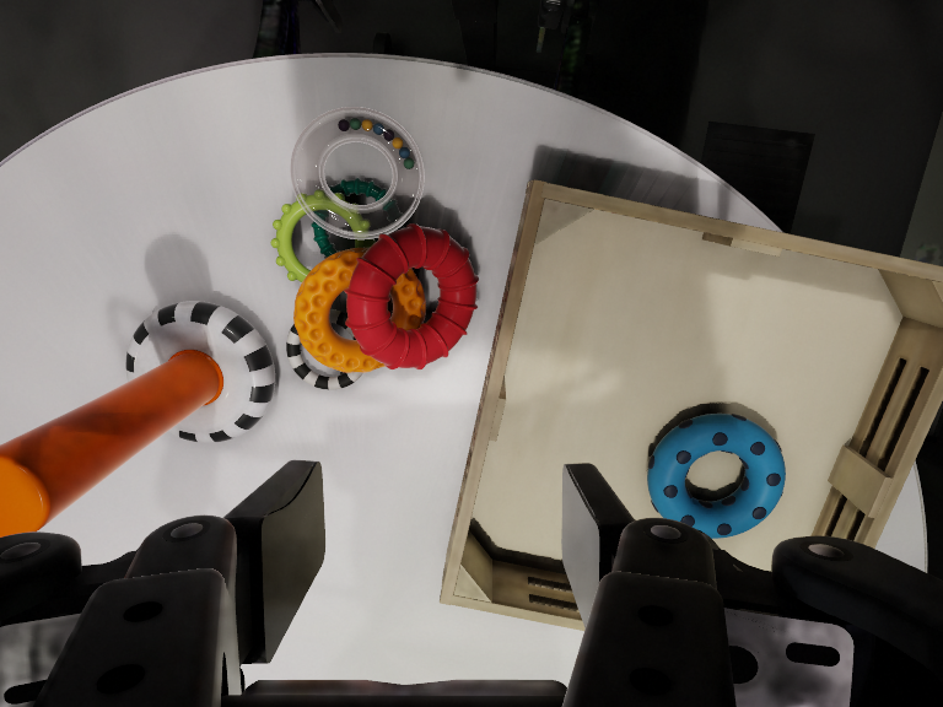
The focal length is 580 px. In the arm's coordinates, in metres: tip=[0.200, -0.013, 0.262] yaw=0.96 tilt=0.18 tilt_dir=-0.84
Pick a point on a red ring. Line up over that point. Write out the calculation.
Red ring: pixel (368, 285)
Spot straight below the gripper: (481, 286)
Offset right in the picture: about -0.064 m
Offset up in the picture: about 0.011 m
Picture right, in the arm's axes = (cos(yaw), sin(yaw)) = (cos(0.96), sin(0.96)) = (0.574, 0.819)
Picture up, in the arm's axes = (-sin(yaw), cos(yaw)) = (-0.819, 0.574)
Move = offset right * picture right + offset up * picture up = -0.064 * (0.574, 0.819) + 0.011 * (-0.819, 0.574) = (-0.046, -0.046) m
New position = tip + move = (0.200, -0.013) + (-0.046, -0.046) = (0.154, -0.059) m
Length of the move = sqrt((-0.046)^2 + (-0.046)^2) = 0.065 m
Lined up already (within 0.02 m)? 0.065 >= 0.02, so no
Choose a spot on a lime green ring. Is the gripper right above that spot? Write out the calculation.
Lime green ring: pixel (279, 225)
Spot straight below the gripper: (481, 286)
Offset right in the picture: about -0.131 m
Offset up in the picture: about 0.044 m
Picture right, in the arm's axes = (cos(yaw), sin(yaw)) = (cos(0.96), sin(0.96)) = (0.574, 0.819)
Picture up, in the arm's axes = (-sin(yaw), cos(yaw)) = (-0.819, 0.574)
Move = offset right * picture right + offset up * picture up = -0.131 * (0.574, 0.819) + 0.044 * (-0.819, 0.574) = (-0.111, -0.082) m
New position = tip + move = (0.200, -0.013) + (-0.111, -0.082) = (0.089, -0.095) m
Length of the move = sqrt((-0.111)^2 + (-0.082)^2) = 0.138 m
Lined up (within 0.02 m)? 0.138 >= 0.02, so no
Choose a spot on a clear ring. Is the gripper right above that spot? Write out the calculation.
Clear ring: pixel (353, 217)
Spot straight below the gripper: (481, 286)
Offset right in the picture: about -0.077 m
Offset up in the picture: about 0.050 m
Picture right, in the arm's axes = (cos(yaw), sin(yaw)) = (cos(0.96), sin(0.96)) = (0.574, 0.819)
Picture up, in the arm's axes = (-sin(yaw), cos(yaw)) = (-0.819, 0.574)
Move = offset right * picture right + offset up * picture up = -0.077 * (0.574, 0.819) + 0.050 * (-0.819, 0.574) = (-0.085, -0.034) m
New position = tip + move = (0.200, -0.013) + (-0.085, -0.034) = (0.115, -0.047) m
Length of the move = sqrt((-0.085)^2 + (-0.034)^2) = 0.092 m
Lined up (within 0.02 m)? 0.092 >= 0.02, so no
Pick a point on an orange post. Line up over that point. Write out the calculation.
Orange post: pixel (213, 366)
Spot straight below the gripper: (481, 286)
Offset right in the picture: about -0.187 m
Offset up in the picture: about -0.053 m
Picture right, in the arm's axes = (cos(yaw), sin(yaw)) = (cos(0.96), sin(0.96)) = (0.574, 0.819)
Picture up, in the arm's axes = (-sin(yaw), cos(yaw)) = (-0.819, 0.574)
Move = offset right * picture right + offset up * picture up = -0.187 * (0.574, 0.819) + (-0.053) * (-0.819, 0.574) = (-0.064, -0.184) m
New position = tip + move = (0.200, -0.013) + (-0.064, -0.184) = (0.136, -0.197) m
Length of the move = sqrt((-0.064)^2 + (-0.184)^2) = 0.195 m
Lined up already (within 0.02 m)? 0.195 >= 0.02, so no
